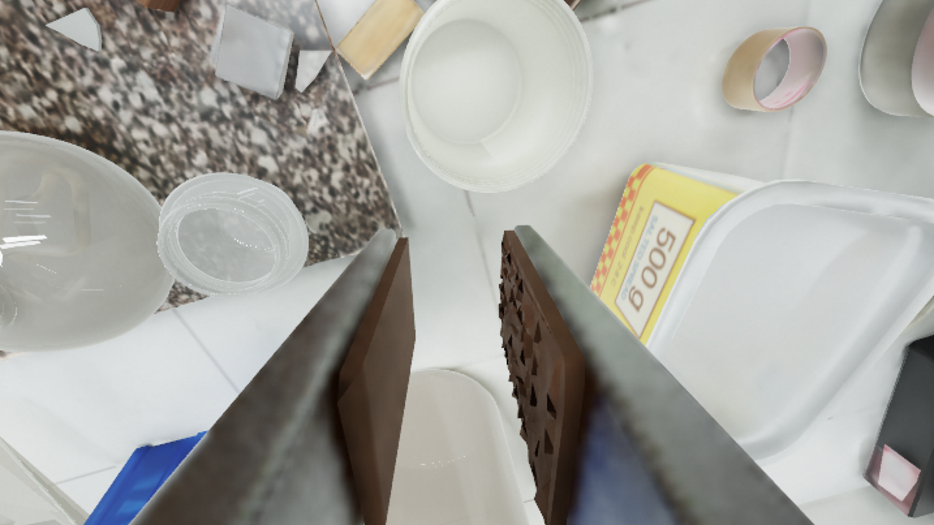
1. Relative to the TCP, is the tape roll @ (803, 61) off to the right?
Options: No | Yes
Yes
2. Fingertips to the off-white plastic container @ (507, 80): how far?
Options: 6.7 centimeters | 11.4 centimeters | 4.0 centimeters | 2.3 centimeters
11.4 centimeters
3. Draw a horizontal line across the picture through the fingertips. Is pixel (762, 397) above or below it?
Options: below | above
below
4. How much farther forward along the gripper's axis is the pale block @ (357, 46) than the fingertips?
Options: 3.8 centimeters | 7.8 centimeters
7.8 centimeters
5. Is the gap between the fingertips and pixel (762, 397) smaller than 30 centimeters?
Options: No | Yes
Yes
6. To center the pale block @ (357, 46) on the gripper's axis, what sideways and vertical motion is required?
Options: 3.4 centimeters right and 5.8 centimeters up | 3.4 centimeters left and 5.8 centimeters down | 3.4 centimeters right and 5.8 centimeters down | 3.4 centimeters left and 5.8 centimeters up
3.4 centimeters left and 5.8 centimeters up
